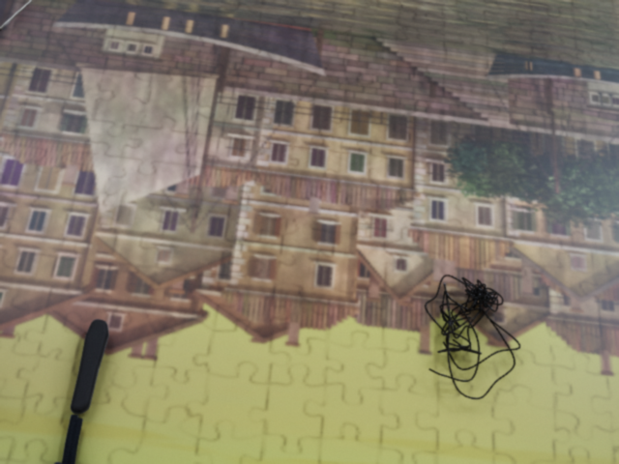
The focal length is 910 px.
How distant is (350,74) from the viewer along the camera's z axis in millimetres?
343

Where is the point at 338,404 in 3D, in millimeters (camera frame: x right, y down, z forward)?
(9, 53, 279)

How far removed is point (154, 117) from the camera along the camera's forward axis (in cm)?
32.4

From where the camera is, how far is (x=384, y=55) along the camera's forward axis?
0.350 m

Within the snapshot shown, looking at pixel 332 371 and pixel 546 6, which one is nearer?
pixel 332 371

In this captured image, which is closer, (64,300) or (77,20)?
(64,300)

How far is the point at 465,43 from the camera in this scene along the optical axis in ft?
1.173

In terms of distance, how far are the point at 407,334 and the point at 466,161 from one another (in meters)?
0.073

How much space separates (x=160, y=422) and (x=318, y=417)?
4.7 centimetres

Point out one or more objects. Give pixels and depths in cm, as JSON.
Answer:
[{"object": "tangled black thread", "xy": [486, 296], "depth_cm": 29.6}]

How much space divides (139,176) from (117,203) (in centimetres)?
1.3

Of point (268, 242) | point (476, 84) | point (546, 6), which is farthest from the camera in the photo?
point (546, 6)

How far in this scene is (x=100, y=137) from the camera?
31.8cm

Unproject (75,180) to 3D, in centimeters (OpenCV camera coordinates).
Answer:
(-7.9, -1.7, 30.8)

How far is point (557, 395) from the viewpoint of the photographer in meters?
0.288

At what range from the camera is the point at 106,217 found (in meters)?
0.302

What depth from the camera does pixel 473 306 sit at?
29.7cm
